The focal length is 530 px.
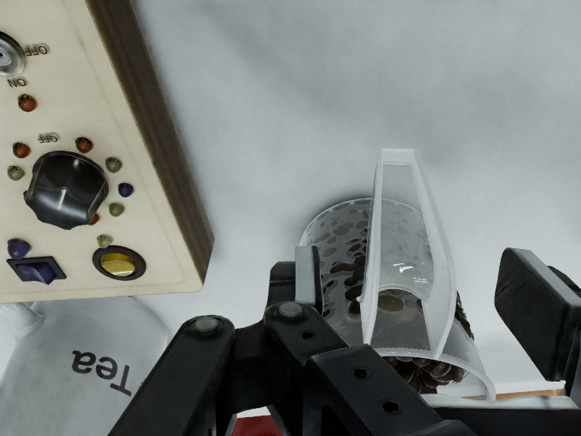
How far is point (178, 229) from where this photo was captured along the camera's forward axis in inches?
8.47

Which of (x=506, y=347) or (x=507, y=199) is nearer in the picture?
(x=507, y=199)

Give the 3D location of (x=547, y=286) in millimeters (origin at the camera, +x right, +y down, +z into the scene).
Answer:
(65, 17, 134)

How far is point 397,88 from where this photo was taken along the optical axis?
0.657ft

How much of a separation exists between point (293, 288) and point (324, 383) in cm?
5.0

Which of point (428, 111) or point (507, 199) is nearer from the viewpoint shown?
point (428, 111)

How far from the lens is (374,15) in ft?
0.59

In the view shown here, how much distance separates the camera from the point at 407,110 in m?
0.21

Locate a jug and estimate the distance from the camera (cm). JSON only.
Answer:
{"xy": [405, 213], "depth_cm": 18.3}

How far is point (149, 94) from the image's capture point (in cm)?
18.9

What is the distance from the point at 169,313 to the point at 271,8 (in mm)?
197

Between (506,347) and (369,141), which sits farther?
(506,347)

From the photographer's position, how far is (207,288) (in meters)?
0.29

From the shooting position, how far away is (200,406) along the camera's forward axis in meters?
0.09

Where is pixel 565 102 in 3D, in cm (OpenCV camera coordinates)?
(10.6, -4.4, 20.3)

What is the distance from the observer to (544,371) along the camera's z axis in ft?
0.44

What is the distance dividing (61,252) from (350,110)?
137 mm

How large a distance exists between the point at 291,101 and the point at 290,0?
0.130ft
